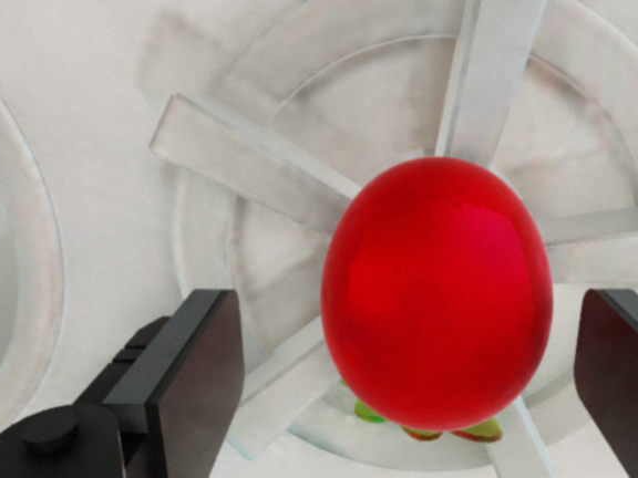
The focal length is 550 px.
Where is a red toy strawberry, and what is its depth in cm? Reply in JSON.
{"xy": [410, 297], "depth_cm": 9.1}
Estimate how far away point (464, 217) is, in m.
0.092
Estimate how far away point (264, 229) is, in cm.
14.2
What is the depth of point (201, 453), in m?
0.078
